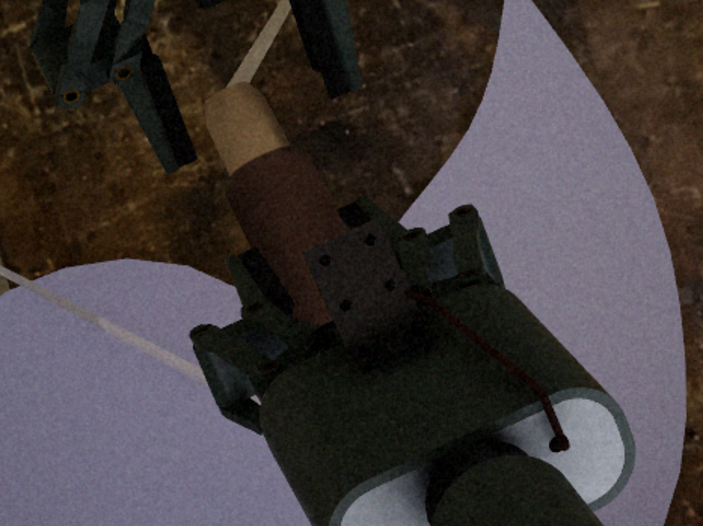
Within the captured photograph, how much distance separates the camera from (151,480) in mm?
1289

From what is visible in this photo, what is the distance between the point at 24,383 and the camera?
50.95 inches

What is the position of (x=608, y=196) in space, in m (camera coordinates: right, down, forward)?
(0.104, -0.027, 1.317)

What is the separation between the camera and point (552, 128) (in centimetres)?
132.2

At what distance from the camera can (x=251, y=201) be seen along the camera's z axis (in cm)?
116.2

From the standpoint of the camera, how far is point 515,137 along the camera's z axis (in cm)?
132.1

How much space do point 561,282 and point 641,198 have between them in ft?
0.158

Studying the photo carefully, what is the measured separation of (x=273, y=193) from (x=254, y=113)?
0.032 meters

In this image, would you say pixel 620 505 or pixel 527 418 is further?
pixel 620 505

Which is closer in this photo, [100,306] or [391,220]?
[391,220]

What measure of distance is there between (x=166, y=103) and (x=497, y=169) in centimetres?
23.0

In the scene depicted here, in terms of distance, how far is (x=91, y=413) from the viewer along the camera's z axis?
129.3cm

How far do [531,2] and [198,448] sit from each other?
229 millimetres

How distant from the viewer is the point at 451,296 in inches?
41.86

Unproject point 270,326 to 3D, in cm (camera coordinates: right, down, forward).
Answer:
(-2.7, 2.1, 109.9)

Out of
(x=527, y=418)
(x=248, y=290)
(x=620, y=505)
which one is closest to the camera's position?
(x=527, y=418)

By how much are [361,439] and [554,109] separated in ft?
1.158

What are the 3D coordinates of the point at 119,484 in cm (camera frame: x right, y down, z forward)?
(-9.2, 8.8, 128.8)

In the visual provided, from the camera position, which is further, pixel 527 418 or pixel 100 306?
pixel 100 306

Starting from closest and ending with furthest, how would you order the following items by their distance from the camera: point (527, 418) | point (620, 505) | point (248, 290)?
1. point (527, 418)
2. point (248, 290)
3. point (620, 505)

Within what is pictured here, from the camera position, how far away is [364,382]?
1.032 meters

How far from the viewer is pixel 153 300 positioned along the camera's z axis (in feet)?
4.273

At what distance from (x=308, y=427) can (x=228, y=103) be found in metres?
0.188
